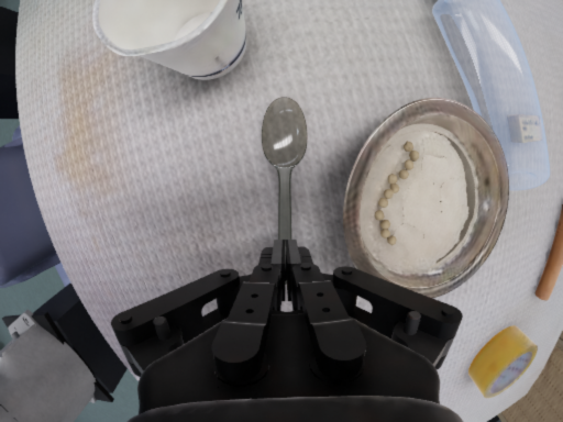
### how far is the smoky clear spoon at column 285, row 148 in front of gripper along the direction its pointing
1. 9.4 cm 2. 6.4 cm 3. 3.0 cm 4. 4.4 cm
3

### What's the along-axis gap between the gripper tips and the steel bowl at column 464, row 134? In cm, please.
0.7 cm

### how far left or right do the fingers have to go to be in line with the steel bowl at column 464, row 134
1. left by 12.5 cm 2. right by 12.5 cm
2

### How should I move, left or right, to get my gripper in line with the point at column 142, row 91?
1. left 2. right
1

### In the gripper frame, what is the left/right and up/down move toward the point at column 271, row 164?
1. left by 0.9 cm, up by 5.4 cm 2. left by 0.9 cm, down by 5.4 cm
1

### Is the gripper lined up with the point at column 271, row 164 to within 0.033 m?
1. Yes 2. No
2

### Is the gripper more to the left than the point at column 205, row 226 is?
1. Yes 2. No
2

